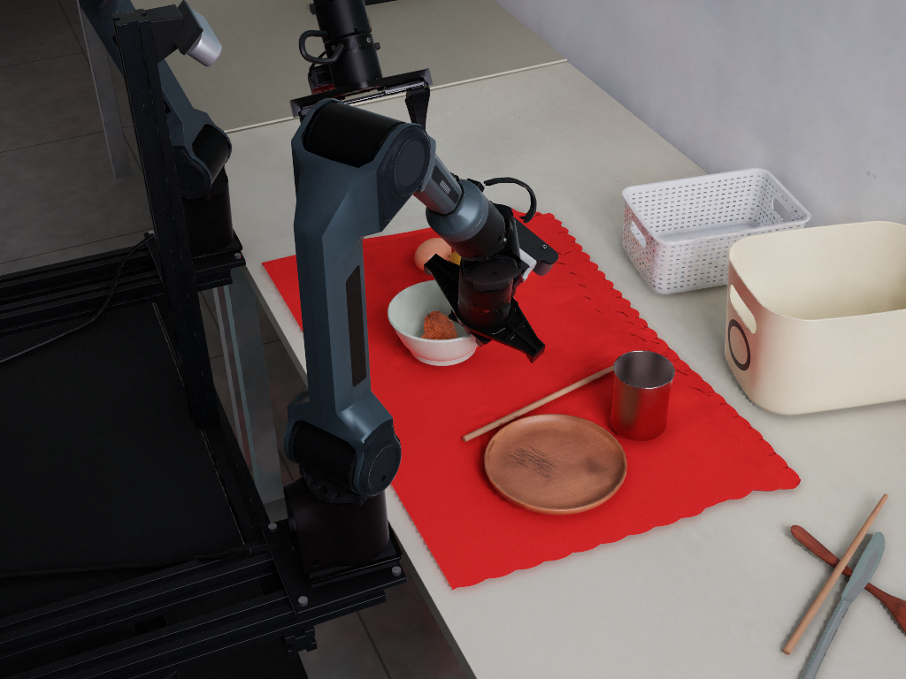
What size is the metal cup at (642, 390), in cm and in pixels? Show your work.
True size ≈ 10.0 cm
Edge pixels: (640, 441), (645, 351)
Size in the image = √((645 − 640)² + (441 − 351)²) = 90 px
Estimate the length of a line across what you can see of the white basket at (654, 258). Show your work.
True size ≈ 24.4 cm
Edge pixels: (623, 244), (810, 216)
Size in the image = √((810 − 623)² + (244 − 216)²) = 189 px
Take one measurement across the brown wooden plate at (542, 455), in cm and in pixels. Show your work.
True size ≈ 15.3 cm
Edge pixels: (484, 464), (627, 464)
Size in the image = 627 − 484 = 143 px
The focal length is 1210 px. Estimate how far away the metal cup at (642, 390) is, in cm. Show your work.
Depth = focal length × true size / size in the image = 1210 × 10.0 / 90 = 134.4 cm
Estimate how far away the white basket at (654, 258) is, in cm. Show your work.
Depth = focal length × true size / size in the image = 1210 × 24.4 / 189 = 156.2 cm
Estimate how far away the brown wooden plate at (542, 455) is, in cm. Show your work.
Depth = focal length × true size / size in the image = 1210 × 15.3 / 143 = 129.5 cm
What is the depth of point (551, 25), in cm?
217.0
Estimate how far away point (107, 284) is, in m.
1.587
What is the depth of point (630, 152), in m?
1.878
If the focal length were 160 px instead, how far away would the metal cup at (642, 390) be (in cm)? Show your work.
Depth = focal length × true size / size in the image = 160 × 10.0 / 90 = 17.8 cm
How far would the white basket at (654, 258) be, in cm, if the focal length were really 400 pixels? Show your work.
Depth = focal length × true size / size in the image = 400 × 24.4 / 189 = 51.6 cm
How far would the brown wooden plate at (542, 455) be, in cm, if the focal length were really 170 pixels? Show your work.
Depth = focal length × true size / size in the image = 170 × 15.3 / 143 = 18.2 cm
